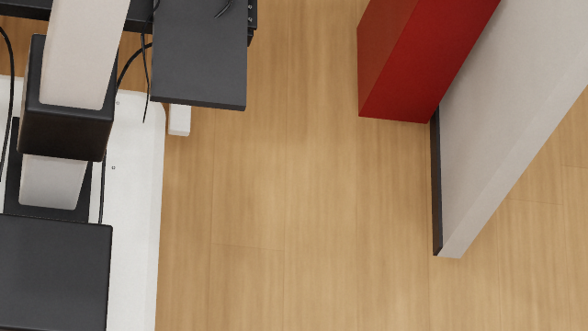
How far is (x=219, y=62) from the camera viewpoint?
11.721 feet

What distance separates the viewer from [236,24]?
3.623m

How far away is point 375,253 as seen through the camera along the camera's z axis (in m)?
4.433

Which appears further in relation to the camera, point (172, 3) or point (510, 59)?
point (510, 59)

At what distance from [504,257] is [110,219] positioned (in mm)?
1126

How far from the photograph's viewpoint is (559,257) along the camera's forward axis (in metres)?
4.542

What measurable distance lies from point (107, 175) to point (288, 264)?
0.638m

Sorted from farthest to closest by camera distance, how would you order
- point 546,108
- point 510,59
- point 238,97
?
point 510,59 → point 546,108 → point 238,97

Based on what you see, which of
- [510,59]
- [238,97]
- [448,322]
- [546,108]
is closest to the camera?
[238,97]

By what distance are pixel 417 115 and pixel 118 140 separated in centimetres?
94.9

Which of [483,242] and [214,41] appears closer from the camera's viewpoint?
[214,41]

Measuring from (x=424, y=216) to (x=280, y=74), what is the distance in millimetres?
518

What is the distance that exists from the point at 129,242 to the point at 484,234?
1068mm

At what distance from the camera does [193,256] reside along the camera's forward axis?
14.177ft

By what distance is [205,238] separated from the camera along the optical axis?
171.23 inches

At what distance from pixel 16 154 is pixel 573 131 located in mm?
1586

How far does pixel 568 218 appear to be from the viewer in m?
4.601

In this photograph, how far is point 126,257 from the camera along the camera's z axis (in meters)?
3.831

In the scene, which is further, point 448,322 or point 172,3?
point 448,322

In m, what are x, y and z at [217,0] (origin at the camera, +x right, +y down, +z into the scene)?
(-0.154, -0.332, 3.638)

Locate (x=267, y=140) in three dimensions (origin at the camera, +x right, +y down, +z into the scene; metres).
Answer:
(-0.065, -0.063, 4.511)

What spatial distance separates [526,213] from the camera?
15.026 feet

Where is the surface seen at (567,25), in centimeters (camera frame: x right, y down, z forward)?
(55.9, -28.7, 369.9)
